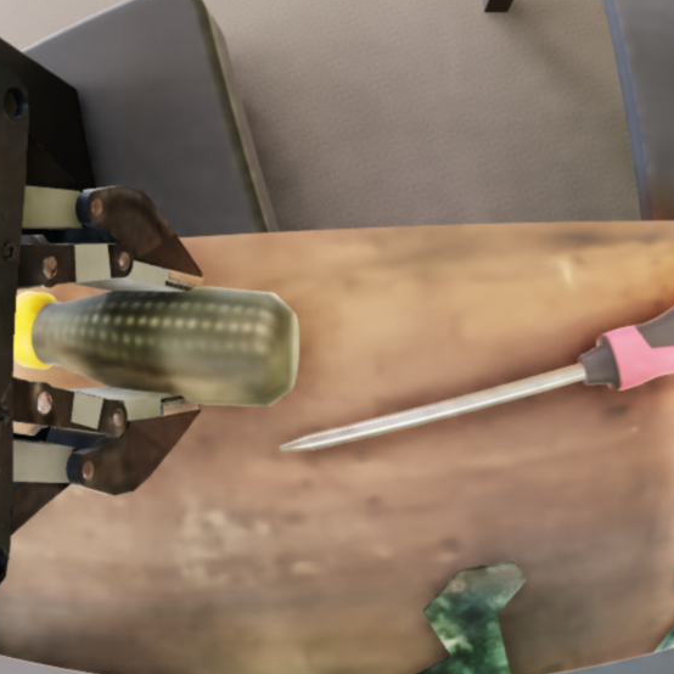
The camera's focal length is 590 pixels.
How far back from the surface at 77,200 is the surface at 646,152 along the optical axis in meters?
Approximately 0.259 meters.
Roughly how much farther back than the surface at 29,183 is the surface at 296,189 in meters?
Approximately 0.837 meters.
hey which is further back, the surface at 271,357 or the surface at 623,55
The surface at 623,55.
